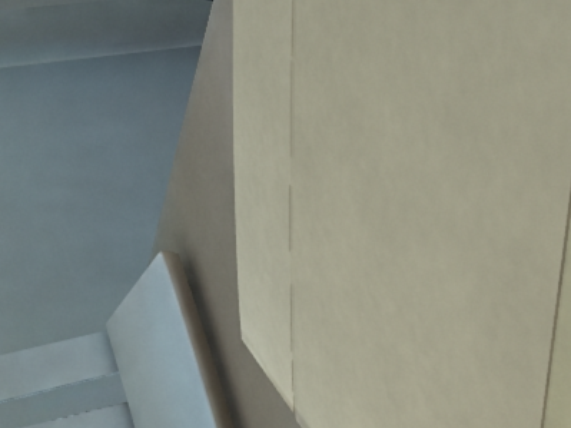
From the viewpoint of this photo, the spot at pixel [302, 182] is 33.2 cm away.
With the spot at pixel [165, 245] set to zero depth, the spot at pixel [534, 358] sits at -53.7 cm.
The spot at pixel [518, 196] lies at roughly 22.5 cm from the camera.
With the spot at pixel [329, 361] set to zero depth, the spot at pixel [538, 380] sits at -10.9 cm.
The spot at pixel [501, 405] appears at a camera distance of 25.3 cm.
